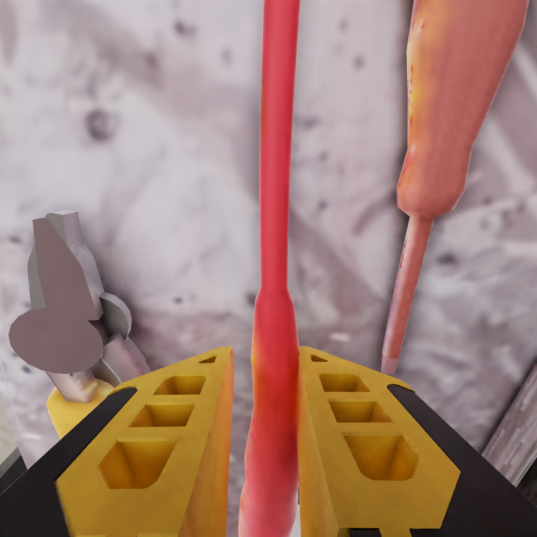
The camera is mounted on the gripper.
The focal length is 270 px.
**Question:** To aim at the screwdriver located at <441, 60>, where should the TCP go, across and up or down?
**Answer:** In the plane normal to the approach direction, the tool must move to align with the screwdriver located at <441, 60> by 4.5 cm to the right and 8.7 cm up.

**Question:** Looking at this photo, what's the depth of the screwdriver located at <441, 60>?
**Answer:** From the viewpoint of this photo, the screwdriver located at <441, 60> is 6.8 cm away.

